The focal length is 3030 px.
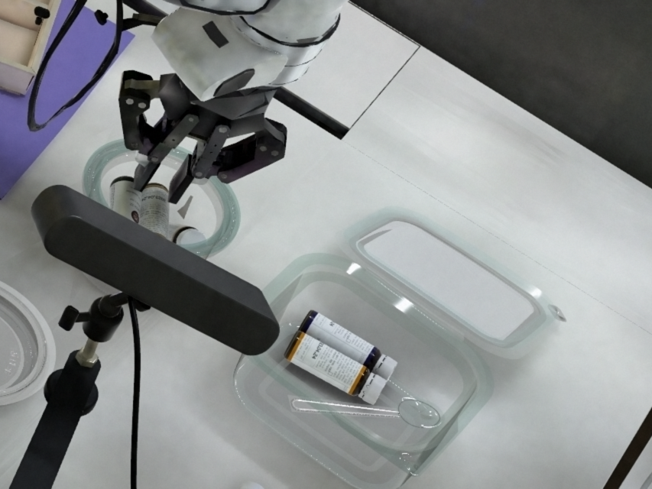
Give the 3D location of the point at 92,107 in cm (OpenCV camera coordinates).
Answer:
(-18.6, -11.0, 242.1)

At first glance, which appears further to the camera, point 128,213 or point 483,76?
point 483,76

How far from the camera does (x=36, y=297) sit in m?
2.25

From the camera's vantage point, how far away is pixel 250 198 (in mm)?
2414

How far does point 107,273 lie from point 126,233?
2.6 cm

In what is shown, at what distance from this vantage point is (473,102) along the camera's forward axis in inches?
102.76

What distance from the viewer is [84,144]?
7.829ft

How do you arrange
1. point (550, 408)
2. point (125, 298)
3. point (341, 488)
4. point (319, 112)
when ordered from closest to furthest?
point (125, 298)
point (341, 488)
point (550, 408)
point (319, 112)

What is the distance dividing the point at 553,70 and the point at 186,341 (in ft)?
1.71

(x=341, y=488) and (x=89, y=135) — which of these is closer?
(x=341, y=488)

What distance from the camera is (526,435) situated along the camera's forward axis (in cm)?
233.6

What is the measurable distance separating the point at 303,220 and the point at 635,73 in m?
0.36

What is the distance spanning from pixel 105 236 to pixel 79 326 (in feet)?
1.61

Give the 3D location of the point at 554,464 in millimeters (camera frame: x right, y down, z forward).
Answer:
(175, 169, 2325)

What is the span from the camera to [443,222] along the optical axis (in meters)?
2.48

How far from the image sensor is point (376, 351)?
7.552 ft

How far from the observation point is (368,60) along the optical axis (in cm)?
259.6
